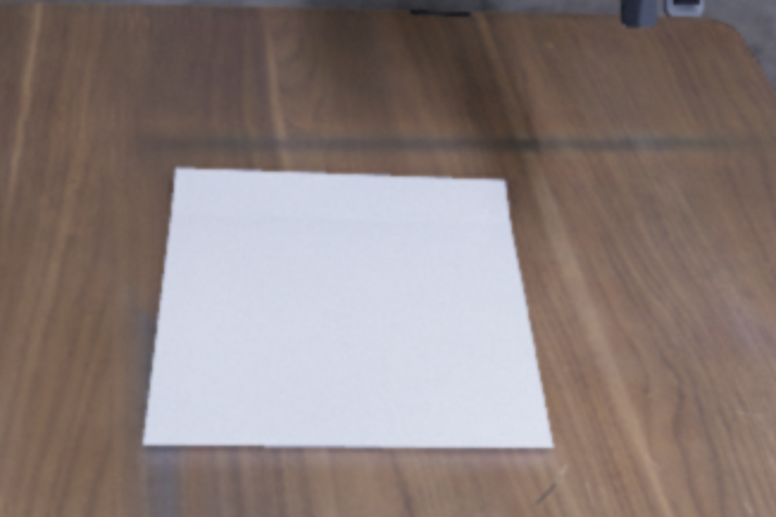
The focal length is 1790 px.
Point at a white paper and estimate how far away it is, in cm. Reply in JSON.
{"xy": [339, 282], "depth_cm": 108.8}
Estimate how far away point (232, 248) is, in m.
1.11
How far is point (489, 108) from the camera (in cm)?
132.3
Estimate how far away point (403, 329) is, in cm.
105.3
